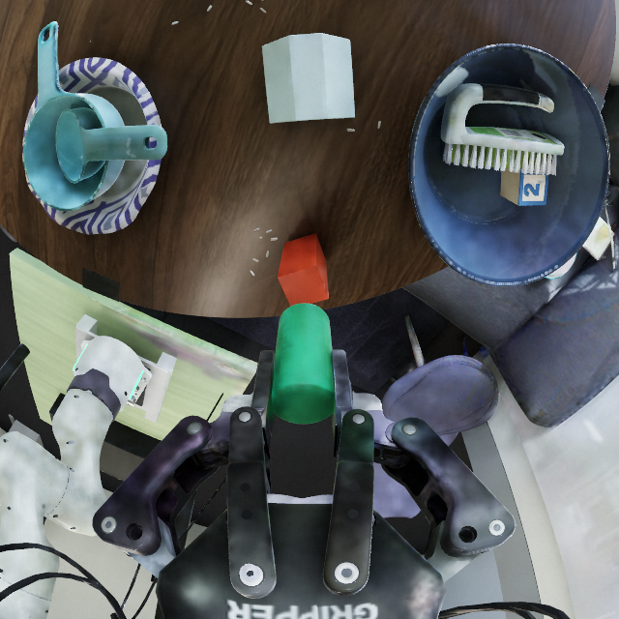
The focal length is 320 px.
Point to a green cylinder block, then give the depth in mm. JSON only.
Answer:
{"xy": [299, 345], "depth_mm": 144}

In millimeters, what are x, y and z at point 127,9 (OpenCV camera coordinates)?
(-147, -242, 141)

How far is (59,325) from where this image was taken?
0.652 m

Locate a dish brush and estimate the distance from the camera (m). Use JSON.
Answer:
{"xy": [487, 146], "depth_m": 0.182}

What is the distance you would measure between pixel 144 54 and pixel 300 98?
0.514 feet

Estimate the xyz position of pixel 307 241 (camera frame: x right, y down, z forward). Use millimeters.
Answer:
(-2, -55, 252)

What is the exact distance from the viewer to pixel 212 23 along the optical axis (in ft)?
0.525

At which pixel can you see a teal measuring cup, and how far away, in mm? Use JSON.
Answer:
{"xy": [80, 153], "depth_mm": 200}

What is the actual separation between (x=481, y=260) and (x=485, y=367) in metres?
1.340

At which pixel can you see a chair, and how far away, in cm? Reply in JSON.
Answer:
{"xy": [465, 395], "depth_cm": 135.1}

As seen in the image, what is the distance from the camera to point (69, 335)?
2.198 feet

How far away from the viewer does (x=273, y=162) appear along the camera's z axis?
228 mm

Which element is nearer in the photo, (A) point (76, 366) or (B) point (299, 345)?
(B) point (299, 345)

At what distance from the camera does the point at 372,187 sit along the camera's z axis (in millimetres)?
238

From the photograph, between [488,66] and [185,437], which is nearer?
[185,437]

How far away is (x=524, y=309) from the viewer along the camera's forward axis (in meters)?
1.082

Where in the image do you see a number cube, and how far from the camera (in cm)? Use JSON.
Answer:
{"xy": [512, 190], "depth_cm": 20.8}

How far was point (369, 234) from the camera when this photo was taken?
26.2cm

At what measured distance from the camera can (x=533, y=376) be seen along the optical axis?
1.027 metres

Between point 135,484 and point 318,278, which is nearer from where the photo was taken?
point 135,484

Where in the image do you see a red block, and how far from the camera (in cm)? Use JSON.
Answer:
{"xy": [299, 279], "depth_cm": 21.7}

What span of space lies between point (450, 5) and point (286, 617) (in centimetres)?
34.3

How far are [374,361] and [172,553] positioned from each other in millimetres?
1809
